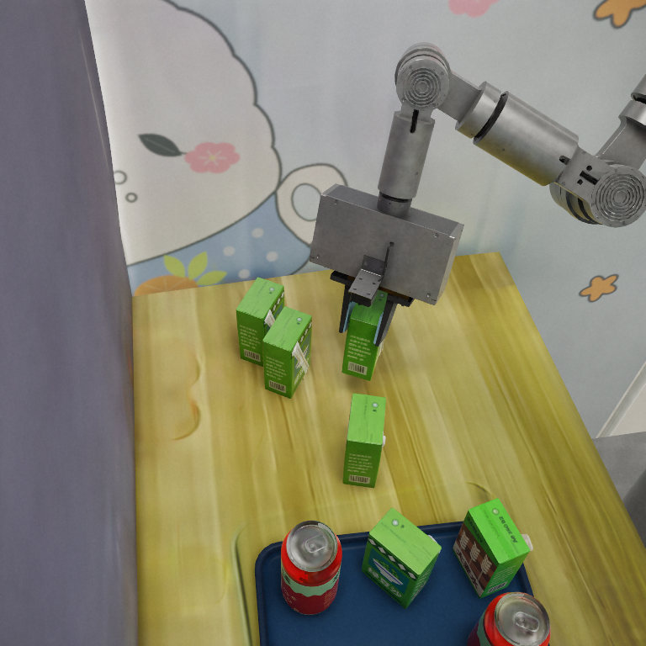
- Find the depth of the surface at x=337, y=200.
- 0.770 m
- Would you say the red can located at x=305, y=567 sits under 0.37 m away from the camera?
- no
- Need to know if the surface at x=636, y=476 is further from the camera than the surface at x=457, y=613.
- yes
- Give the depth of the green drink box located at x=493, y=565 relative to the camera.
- 0.715 m
